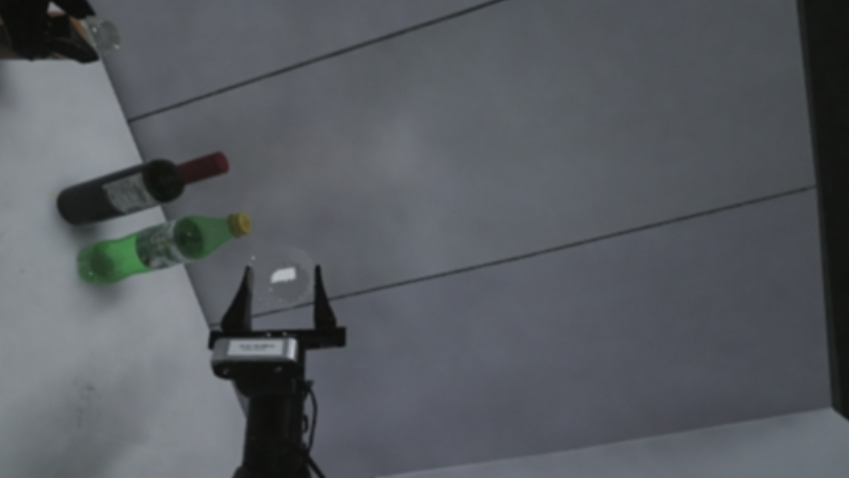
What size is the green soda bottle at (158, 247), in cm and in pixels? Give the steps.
Actual size ≈ 22.5 cm
Edge pixels: (77, 270), (230, 227)
Apparent size = sqrt((230 - 77)^2 + (270 - 227)^2) = 159 px
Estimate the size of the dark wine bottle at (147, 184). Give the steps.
Actual size ≈ 22.2 cm
Edge pixels: (58, 211), (209, 166)
Apparent size = sqrt((209 - 58)^2 + (211 - 166)^2) = 158 px
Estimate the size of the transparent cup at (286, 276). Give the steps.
Actual size ≈ 8.2 cm
Edge pixels: (246, 276), (315, 276)
Apparent size = 315 - 246 = 69 px
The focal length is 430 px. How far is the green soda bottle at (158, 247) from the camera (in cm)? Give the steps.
Distance = focal length * actual size / apparent size = 430 * 22.5 / 159 = 60.8 cm
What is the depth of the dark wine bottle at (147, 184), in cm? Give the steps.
Distance = focal length * actual size / apparent size = 430 * 22.2 / 158 = 60.4 cm
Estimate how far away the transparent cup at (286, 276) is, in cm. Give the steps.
Distance = focal length * actual size / apparent size = 430 * 8.2 / 69 = 51.1 cm
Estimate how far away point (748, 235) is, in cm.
68.5
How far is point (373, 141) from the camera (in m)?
0.716
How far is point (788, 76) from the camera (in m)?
0.629
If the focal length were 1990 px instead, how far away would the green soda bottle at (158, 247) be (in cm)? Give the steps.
Distance = focal length * actual size / apparent size = 1990 * 22.5 / 159 = 281.6 cm
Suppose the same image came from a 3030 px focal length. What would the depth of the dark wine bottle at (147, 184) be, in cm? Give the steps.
Distance = focal length * actual size / apparent size = 3030 * 22.2 / 158 = 425.7 cm
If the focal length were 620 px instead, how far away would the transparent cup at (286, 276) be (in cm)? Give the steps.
Distance = focal length * actual size / apparent size = 620 * 8.2 / 69 = 73.7 cm
